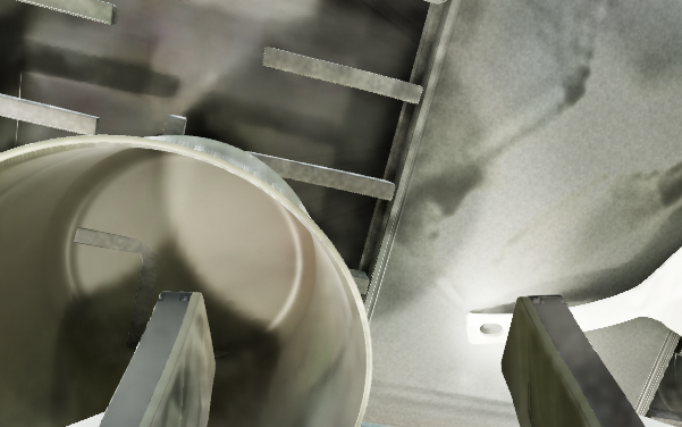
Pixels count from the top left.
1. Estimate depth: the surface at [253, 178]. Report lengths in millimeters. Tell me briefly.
152 millimeters.
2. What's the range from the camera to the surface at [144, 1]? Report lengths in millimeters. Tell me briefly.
It's roughly 284 millimeters from the lens.
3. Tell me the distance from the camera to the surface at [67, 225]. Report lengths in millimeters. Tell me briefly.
The surface at [67, 225] sits about 256 millimeters away.
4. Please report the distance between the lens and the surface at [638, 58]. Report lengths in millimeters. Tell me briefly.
Roughly 285 millimeters.
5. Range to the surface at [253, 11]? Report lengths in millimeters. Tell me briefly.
The depth is 293 millimeters.
